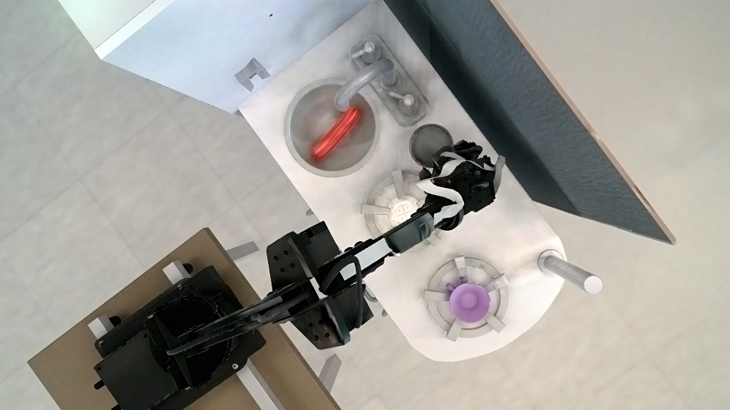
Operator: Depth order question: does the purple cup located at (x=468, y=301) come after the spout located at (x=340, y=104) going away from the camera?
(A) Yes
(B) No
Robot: (A) Yes
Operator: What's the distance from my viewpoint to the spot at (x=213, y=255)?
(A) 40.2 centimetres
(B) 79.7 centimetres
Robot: (B) 79.7 centimetres
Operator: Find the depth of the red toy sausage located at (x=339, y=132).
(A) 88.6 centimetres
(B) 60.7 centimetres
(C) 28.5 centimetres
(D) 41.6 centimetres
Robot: (A) 88.6 centimetres
